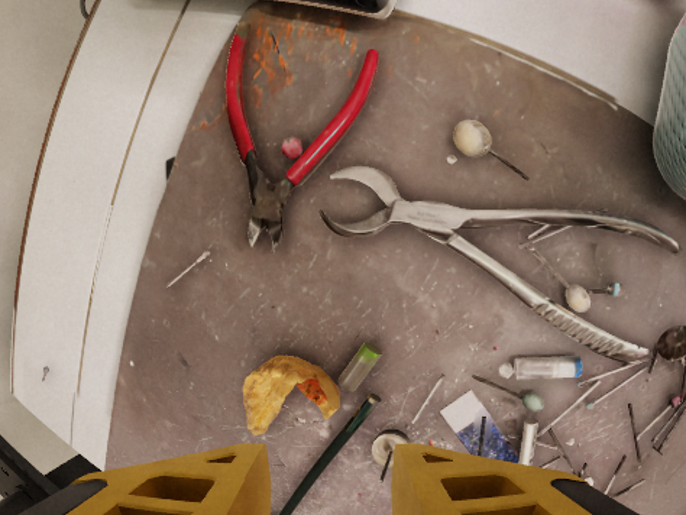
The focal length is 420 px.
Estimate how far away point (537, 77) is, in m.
0.18
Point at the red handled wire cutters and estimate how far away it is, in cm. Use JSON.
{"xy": [267, 191], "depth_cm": 22.1}
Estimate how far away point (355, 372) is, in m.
0.22
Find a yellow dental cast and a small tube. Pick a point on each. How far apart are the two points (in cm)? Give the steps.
Yellow dental cast: pixel (265, 404), depth ≈ 23.5 cm
Small tube: pixel (352, 376), depth ≈ 22.3 cm
Offset across the image ≈ 5.2 cm
Depth offset = 23.5 - 22.3 = 1.2 cm
Total distance = √(offset across the image² + depth offset²) = √(5.2² + 1.2²) = 5.3 cm
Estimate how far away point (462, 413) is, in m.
0.22
